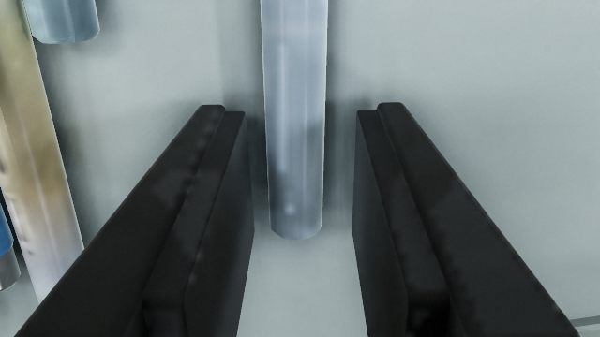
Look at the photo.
<question>Which of these two is further from the camera: the light blue pen located at [294, 36], the spot at pixel [10, 336]? Reply in plain English.</question>
<answer>Measured from the camera, the farther of the light blue pen located at [294, 36] and the spot at pixel [10, 336] is the spot at pixel [10, 336].</answer>
<question>Which of these two is further from the camera: the spot at pixel [223, 162], the spot at pixel [508, 204]? Reply in plain English.</question>
<answer>Measured from the camera, the farther of the spot at pixel [223, 162] and the spot at pixel [508, 204] is the spot at pixel [508, 204].</answer>
<question>Which of these two is further from the camera: the spot at pixel [228, 180], the spot at pixel [287, 279]? Reply in plain English.</question>
<answer>Measured from the camera, the farther of the spot at pixel [228, 180] and the spot at pixel [287, 279] is the spot at pixel [287, 279].</answer>
<question>Find the distance between the spot at pixel [287, 170] and the camera. Reply in plain English.</question>
<answer>By my estimate, the spot at pixel [287, 170] is 7.0 cm from the camera.</answer>
